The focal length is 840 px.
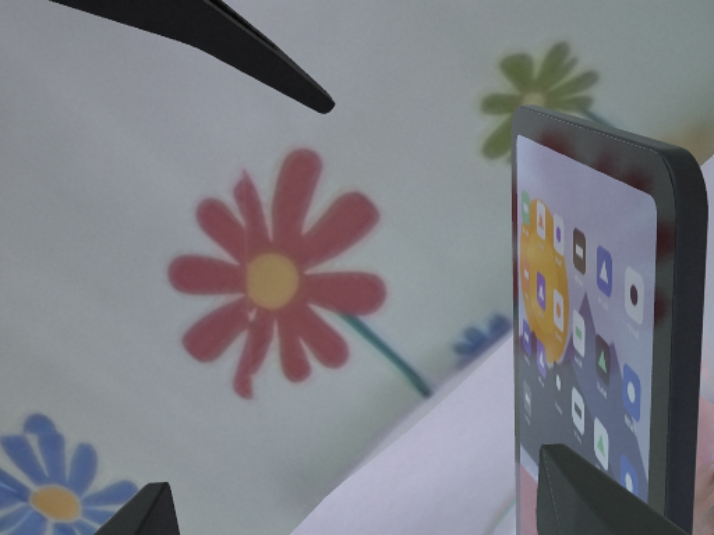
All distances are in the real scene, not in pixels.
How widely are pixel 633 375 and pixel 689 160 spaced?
0.050 metres

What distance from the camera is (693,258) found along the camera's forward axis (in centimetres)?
15.5

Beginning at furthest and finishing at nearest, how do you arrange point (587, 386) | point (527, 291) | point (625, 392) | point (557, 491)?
point (527, 291)
point (587, 386)
point (625, 392)
point (557, 491)

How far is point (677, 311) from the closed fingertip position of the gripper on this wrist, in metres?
0.079

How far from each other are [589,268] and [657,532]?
0.441 ft

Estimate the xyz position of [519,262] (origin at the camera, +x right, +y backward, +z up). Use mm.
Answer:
(56, -287, 2)

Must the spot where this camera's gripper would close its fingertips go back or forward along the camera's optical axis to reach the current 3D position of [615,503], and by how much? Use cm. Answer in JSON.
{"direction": "back", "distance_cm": 2.5}

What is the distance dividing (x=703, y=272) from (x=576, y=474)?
0.248ft

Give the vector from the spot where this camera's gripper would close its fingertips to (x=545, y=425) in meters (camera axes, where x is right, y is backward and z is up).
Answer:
(0.060, -0.153, -0.019)

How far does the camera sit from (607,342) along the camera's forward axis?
0.651ft

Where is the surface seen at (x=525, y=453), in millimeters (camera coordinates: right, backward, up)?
(60, -300, -67)

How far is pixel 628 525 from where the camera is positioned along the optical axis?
8.2cm

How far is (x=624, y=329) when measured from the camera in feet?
0.611

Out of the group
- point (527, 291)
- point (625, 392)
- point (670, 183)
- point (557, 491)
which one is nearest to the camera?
point (557, 491)

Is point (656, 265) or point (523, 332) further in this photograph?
point (523, 332)

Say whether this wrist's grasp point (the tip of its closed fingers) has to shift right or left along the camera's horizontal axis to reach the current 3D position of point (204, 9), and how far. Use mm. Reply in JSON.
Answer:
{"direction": "left", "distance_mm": 28}

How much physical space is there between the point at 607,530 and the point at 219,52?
0.113 metres

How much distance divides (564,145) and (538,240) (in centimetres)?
4.2

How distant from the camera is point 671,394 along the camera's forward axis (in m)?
0.163

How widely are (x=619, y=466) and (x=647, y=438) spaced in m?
0.022

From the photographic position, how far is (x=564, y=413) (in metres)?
0.242

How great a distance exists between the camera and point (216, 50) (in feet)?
0.520

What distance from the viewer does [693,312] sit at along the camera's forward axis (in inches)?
6.23

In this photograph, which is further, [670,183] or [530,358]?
[530,358]

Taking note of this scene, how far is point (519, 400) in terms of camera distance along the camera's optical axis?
0.303 meters

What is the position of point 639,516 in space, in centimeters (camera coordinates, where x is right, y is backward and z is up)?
(2.8, -8.4, -2.5)

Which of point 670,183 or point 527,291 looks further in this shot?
point 527,291
